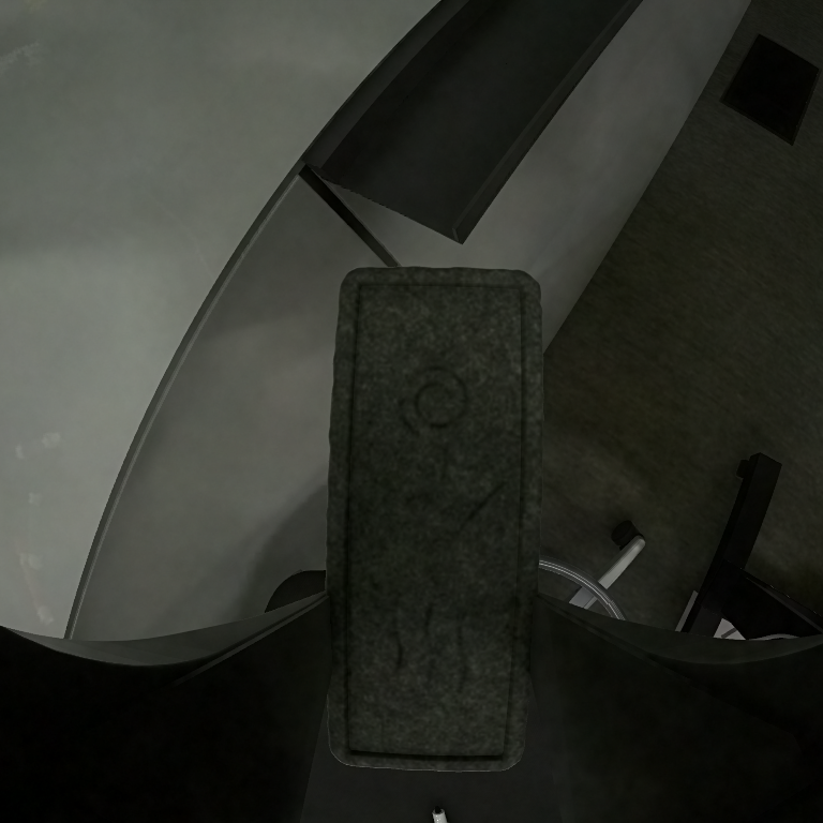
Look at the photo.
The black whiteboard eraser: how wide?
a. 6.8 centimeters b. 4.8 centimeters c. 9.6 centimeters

b

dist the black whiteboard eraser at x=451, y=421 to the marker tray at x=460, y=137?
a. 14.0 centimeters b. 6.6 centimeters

a

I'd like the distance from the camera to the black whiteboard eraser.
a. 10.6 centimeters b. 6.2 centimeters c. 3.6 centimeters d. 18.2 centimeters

a

